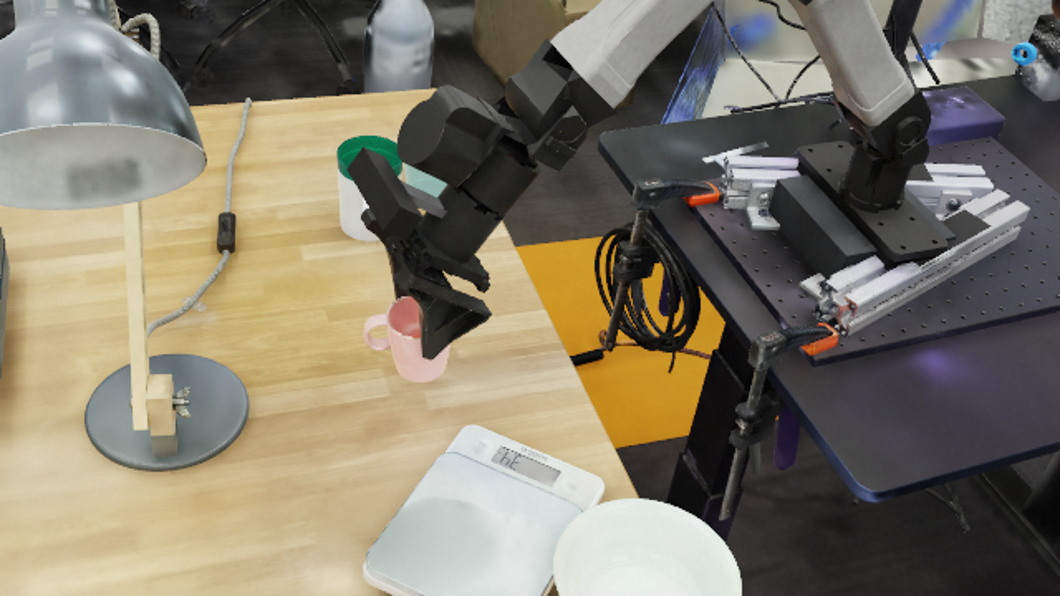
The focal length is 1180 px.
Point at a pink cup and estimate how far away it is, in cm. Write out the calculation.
Position in the image: (408, 366)
Opposite edges: (385, 314), (435, 378)
Size in the image = sqrt((435 - 385)^2 + (378 - 314)^2) = 81 px
Real size ≈ 8.0 cm
Depth = focal length * real size / size in the image = 1180 * 8.0 / 81 = 116.5 cm
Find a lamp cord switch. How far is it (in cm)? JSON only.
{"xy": [224, 230], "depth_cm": 131.1}
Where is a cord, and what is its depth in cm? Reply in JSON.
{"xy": [159, 322], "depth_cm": 113.9}
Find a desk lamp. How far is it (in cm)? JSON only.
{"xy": [81, 96], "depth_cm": 66.7}
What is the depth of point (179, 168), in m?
0.789
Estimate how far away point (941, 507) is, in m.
2.107
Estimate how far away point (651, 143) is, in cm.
144.8
